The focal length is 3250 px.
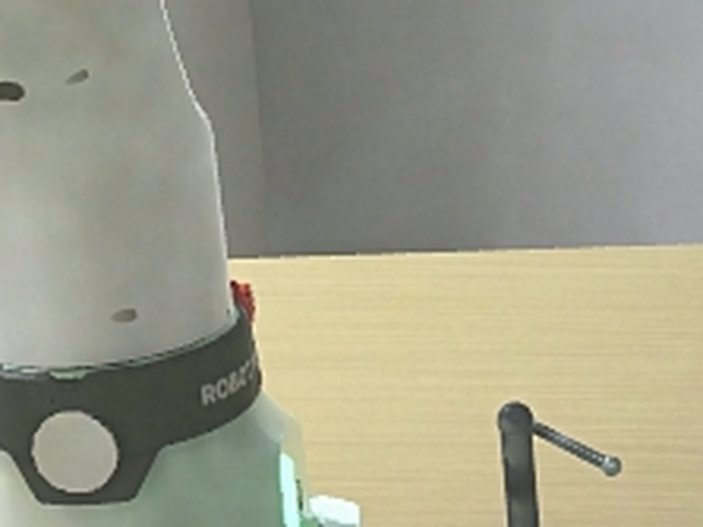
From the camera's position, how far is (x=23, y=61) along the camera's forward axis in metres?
1.21

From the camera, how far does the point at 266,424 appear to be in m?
1.35

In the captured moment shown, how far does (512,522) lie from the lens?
123.4 cm

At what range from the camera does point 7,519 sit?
1.32 metres

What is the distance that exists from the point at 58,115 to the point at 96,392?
0.380 ft

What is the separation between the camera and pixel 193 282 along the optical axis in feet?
4.25

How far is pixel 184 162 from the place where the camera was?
1.28m

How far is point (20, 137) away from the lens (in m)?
1.25

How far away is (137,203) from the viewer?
1268 mm

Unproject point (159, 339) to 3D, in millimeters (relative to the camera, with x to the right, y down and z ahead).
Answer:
(-76, 30, 1287)

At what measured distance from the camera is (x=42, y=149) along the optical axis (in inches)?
49.13

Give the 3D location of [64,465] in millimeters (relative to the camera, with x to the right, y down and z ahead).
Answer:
(-114, 80, 1289)

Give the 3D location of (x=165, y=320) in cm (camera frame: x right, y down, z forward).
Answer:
(-7.4, 2.2, 128.7)

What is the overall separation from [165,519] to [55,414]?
6.2cm
